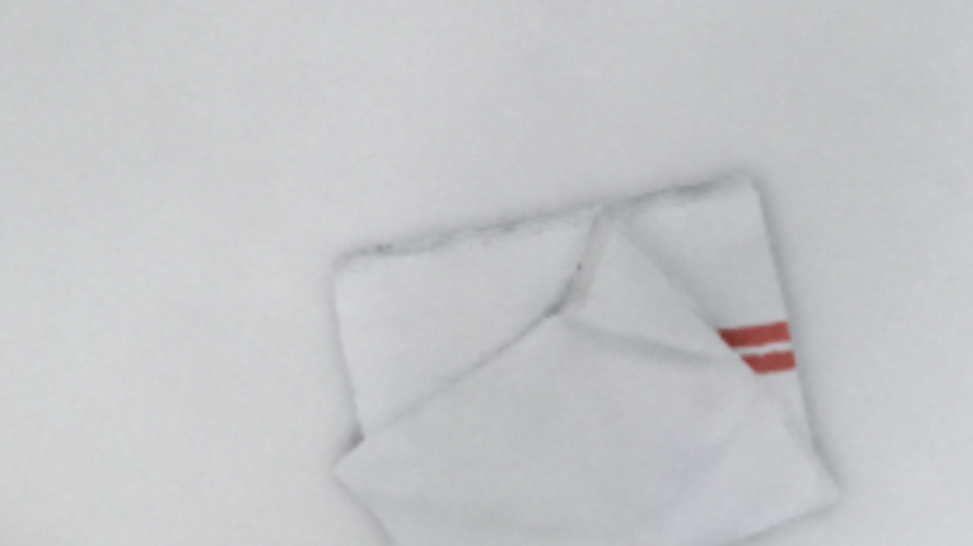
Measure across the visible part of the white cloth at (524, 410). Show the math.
Real size ≈ 23.4 cm
Opposite edges: (336, 462), (790, 339)
Apparent size = sqrt((790 - 336)^2 + (462 - 339)^2) = 470 px
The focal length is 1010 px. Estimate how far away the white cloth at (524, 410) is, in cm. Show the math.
Depth = focal length * real size / apparent size = 1010 * 23.4 / 470 = 50.3 cm
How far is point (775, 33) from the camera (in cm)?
50.1
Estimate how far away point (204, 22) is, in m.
0.490
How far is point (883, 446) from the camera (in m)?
0.503
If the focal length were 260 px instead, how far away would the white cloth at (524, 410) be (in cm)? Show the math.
Depth = focal length * real size / apparent size = 260 * 23.4 / 470 = 12.9 cm
